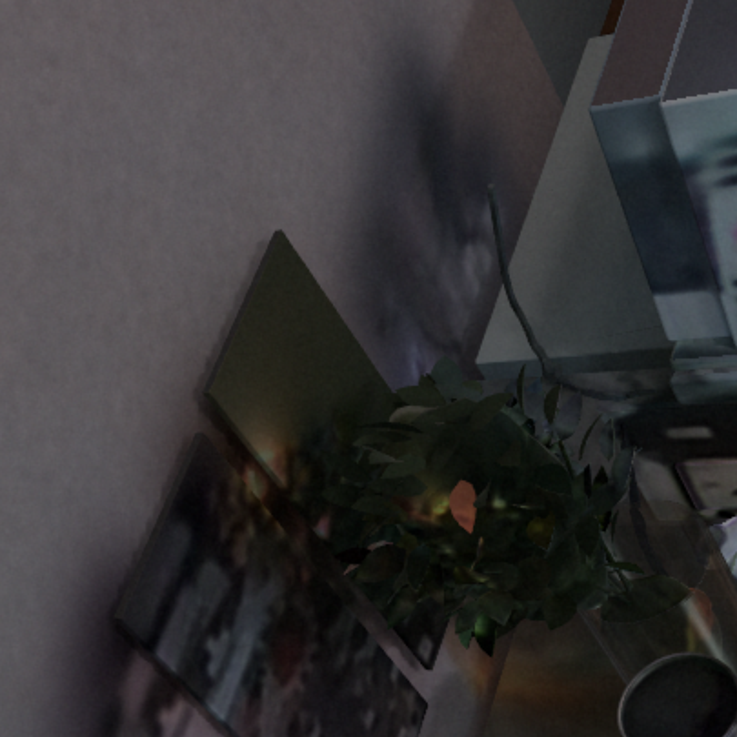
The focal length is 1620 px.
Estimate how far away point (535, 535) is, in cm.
104.9
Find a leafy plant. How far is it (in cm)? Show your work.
Location: (475, 454)
Edge pixels: (340, 562), (633, 455)
Apparent size = √((633 − 340)² + (562 − 455)²) = 312 px
True size ≈ 21.9 cm
Distance from the camera = focal length × true size ÷ apparent size = 1620 × 21.9 ÷ 312 = 113.7 cm
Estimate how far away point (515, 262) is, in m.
1.438
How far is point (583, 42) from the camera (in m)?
1.657
